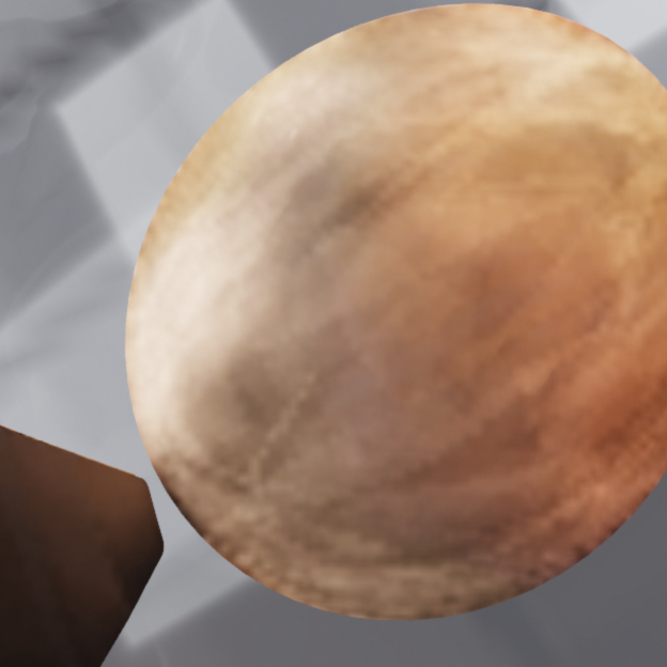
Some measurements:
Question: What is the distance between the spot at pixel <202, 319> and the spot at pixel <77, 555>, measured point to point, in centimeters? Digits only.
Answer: 3.1

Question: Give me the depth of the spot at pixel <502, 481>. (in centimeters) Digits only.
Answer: 7.5

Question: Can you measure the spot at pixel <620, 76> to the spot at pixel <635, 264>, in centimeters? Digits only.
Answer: 2.4

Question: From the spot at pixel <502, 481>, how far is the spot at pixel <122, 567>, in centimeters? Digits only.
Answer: 4.5

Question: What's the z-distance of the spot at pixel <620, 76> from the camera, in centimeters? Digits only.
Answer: 7.8

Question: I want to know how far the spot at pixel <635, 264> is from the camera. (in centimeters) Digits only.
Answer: 7.4

